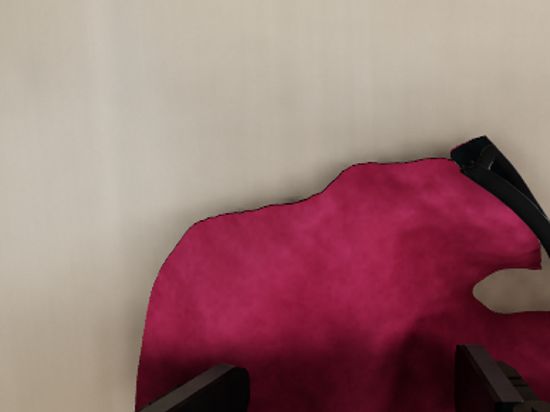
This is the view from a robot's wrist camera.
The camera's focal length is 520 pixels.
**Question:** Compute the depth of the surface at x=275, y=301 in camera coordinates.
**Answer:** Somewhere near 14.1 cm.

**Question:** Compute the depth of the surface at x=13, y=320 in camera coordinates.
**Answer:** Somewhere near 17.8 cm.

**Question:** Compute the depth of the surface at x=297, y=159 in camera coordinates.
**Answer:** Somewhere near 16.0 cm.

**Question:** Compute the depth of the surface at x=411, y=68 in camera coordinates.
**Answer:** Somewhere near 15.3 cm.

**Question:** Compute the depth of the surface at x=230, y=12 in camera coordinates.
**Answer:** Somewhere near 15.8 cm.

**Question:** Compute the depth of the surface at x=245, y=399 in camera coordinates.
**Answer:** Somewhere near 13.5 cm.

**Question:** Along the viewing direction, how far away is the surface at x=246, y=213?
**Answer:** The surface at x=246, y=213 sits about 14.8 cm away.

